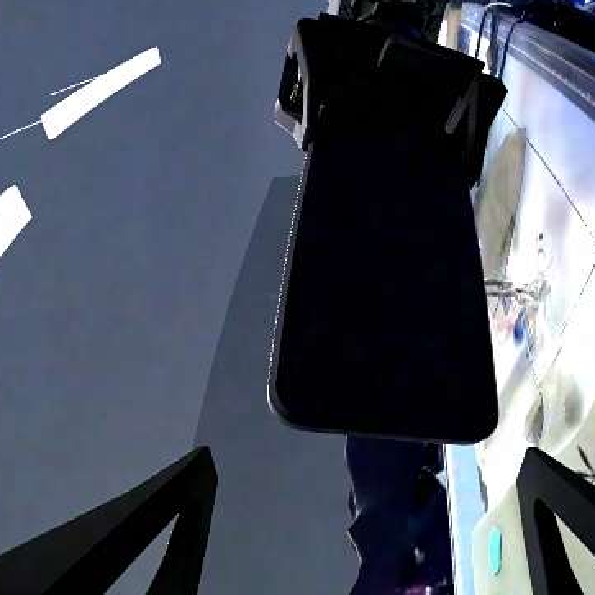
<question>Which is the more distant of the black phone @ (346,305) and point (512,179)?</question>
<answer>point (512,179)</answer>
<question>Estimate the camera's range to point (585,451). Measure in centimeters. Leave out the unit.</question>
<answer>25.9</answer>
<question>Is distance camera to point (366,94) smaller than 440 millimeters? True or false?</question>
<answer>True</answer>
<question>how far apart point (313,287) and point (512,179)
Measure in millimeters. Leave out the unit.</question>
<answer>442</answer>
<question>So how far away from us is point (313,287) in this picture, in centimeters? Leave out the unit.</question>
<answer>13.4</answer>
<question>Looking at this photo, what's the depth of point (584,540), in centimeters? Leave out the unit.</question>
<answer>5.9</answer>
